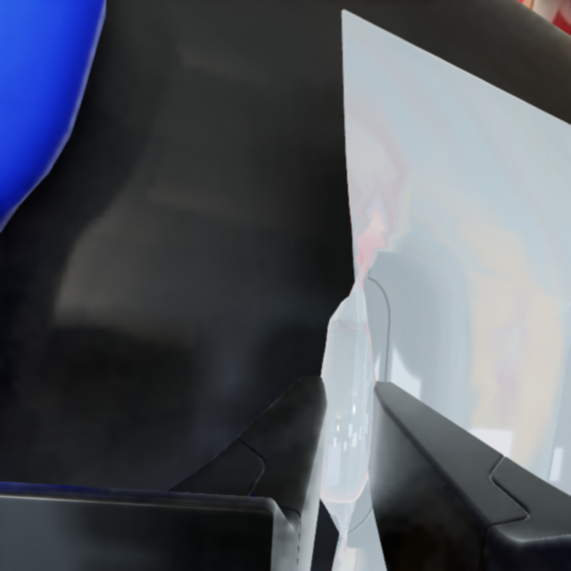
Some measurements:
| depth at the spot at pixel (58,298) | 111 mm |
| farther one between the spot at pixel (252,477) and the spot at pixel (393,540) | the spot at pixel (393,540) |
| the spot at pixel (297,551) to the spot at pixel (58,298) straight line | 75 mm |
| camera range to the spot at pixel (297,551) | 57 mm |
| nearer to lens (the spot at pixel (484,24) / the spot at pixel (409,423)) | the spot at pixel (409,423) |
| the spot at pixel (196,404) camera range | 122 mm |
